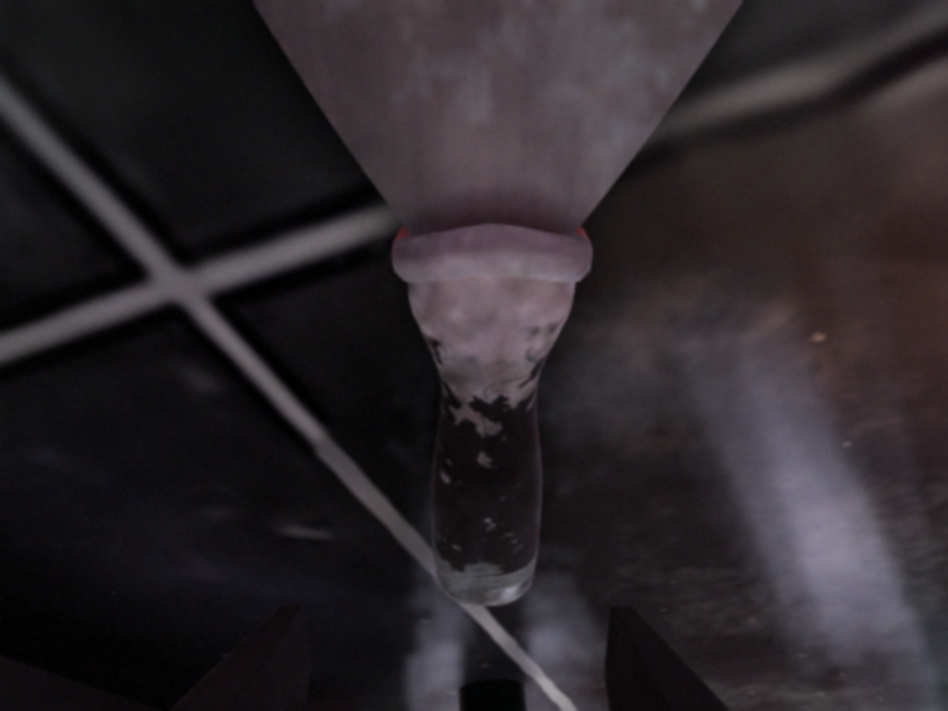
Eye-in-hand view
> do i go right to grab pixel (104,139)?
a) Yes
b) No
b)
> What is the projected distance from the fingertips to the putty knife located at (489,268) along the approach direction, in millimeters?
22 mm.
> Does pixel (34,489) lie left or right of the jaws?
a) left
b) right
a)
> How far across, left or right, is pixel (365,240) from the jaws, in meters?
0.017 m left.
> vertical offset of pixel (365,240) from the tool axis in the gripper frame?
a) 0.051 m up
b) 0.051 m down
a)
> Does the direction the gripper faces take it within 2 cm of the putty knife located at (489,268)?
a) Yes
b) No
b)
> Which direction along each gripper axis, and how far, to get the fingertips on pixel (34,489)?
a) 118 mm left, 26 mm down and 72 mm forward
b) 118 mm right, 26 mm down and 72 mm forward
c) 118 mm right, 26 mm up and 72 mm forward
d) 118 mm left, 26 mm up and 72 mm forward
a)
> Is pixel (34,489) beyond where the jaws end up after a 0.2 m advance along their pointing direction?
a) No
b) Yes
a)
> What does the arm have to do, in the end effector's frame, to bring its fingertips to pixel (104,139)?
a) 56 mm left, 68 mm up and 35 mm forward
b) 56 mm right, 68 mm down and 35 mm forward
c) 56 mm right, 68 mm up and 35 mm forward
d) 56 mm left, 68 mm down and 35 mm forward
a)
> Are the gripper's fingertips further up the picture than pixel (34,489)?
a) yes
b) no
b)
